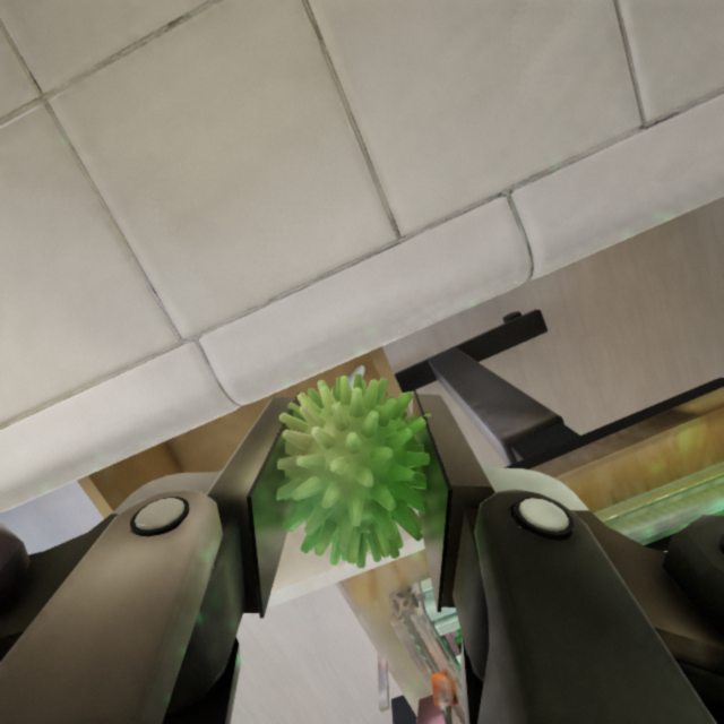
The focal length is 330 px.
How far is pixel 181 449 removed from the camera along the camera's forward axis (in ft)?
1.239

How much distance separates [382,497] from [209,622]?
0.090ft

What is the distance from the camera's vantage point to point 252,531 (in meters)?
0.046

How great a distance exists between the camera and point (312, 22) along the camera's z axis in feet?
0.431

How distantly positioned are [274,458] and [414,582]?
41.3 cm

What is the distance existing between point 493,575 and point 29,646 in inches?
1.45

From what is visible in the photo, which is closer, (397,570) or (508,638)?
(508,638)

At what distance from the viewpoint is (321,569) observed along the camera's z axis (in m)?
0.279

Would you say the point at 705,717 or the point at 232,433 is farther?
the point at 232,433

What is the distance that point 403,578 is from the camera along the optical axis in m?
0.383

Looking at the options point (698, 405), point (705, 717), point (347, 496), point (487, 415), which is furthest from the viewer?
point (487, 415)

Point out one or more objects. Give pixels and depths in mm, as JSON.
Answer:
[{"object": "small green ball", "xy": [346, 451], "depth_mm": 58}]

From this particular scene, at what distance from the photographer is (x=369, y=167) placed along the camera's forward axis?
143 millimetres

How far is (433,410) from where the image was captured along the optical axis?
6.9cm

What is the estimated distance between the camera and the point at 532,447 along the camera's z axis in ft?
1.490

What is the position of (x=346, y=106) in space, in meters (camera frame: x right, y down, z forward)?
(-0.006, -0.106, 0.138)

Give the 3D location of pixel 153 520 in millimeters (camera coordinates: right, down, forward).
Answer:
(-22, 17, 35)

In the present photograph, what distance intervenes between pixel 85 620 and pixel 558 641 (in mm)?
36
